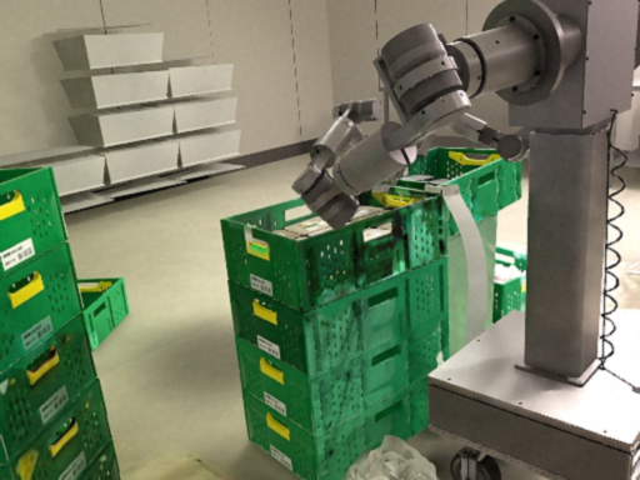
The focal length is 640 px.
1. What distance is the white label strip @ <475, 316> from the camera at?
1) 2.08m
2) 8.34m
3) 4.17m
1
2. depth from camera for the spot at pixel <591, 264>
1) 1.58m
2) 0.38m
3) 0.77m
1
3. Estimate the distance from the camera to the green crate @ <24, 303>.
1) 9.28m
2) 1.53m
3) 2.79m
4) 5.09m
2
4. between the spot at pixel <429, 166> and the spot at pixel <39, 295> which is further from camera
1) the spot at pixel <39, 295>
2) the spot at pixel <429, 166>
2
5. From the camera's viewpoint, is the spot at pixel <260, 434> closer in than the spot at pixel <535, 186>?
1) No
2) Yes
1
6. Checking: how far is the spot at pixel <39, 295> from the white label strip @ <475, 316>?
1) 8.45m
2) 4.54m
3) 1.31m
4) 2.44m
3
